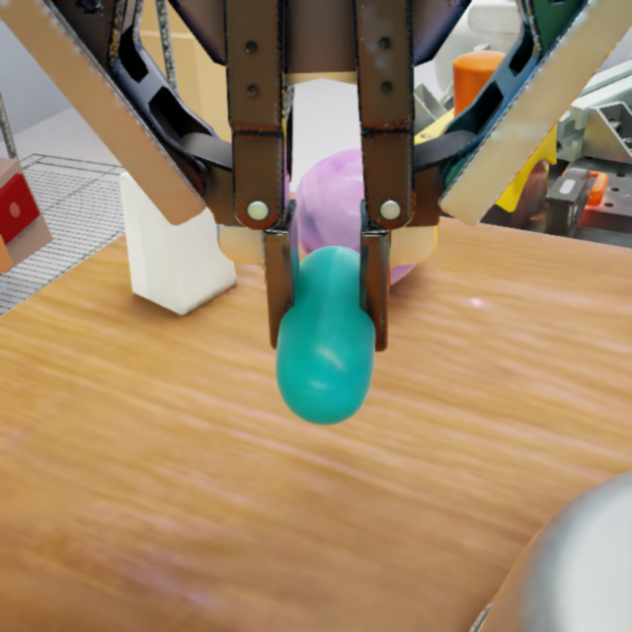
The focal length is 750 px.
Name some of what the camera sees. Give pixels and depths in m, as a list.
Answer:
- teal cucumber (316, 390): 0.174 m
- clamp (565, 216): 0.418 m

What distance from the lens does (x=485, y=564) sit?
8.29 inches

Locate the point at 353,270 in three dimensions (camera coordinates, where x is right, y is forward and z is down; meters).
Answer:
(0.010, 0.209, -0.013)

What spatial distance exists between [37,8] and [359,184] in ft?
0.54

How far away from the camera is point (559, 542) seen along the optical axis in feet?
0.51

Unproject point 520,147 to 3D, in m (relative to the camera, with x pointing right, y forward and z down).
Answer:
(0.045, 0.163, -0.037)

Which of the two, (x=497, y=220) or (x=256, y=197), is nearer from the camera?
(x=256, y=197)

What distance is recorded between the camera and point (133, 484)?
0.24 metres

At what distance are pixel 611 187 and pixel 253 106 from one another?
40.2cm

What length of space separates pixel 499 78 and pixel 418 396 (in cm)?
12.9

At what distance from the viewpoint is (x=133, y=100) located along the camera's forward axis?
16.7cm

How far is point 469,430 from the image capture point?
25.7 cm

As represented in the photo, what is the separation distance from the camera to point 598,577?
0.15 metres

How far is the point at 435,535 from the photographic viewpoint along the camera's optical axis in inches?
8.65

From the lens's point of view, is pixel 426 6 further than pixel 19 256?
No

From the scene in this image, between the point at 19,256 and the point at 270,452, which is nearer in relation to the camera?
the point at 270,452

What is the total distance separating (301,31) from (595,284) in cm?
22.0

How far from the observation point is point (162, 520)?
0.23m
